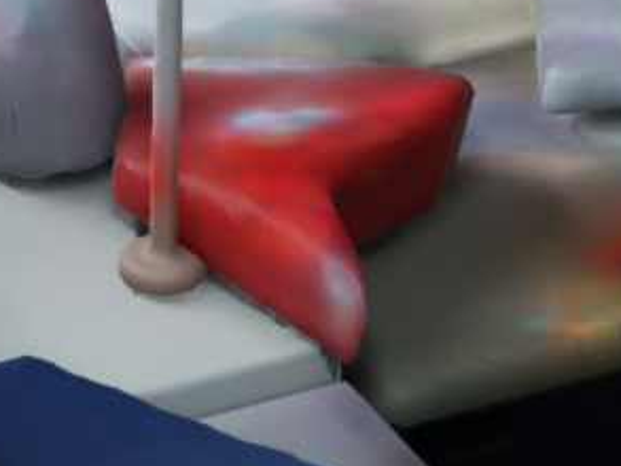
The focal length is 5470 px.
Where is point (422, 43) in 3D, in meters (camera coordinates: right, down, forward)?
(0.071, -0.121, 3.479)

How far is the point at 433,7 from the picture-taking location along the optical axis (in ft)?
11.516

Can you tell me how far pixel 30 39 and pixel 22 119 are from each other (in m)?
0.053

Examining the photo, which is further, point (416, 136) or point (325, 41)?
point (325, 41)

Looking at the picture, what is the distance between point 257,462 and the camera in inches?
119.25

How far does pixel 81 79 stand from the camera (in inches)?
128.22

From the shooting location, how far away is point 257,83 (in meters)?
3.311

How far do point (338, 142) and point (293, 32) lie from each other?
26.8cm

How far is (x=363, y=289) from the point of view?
10.225 ft

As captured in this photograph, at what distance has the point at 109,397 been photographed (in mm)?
3070

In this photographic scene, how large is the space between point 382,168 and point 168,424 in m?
0.262

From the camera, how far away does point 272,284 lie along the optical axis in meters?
3.160

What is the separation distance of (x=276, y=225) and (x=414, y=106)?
15.7cm

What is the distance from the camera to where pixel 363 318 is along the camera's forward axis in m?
3.113

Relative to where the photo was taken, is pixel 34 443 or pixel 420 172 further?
pixel 420 172

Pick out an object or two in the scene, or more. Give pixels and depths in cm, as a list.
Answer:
- thread cone (37, 106): 325.8 cm
- red bag (287, 229): 314.9 cm

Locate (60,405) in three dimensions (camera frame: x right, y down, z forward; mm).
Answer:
(-140, 97, 3060)
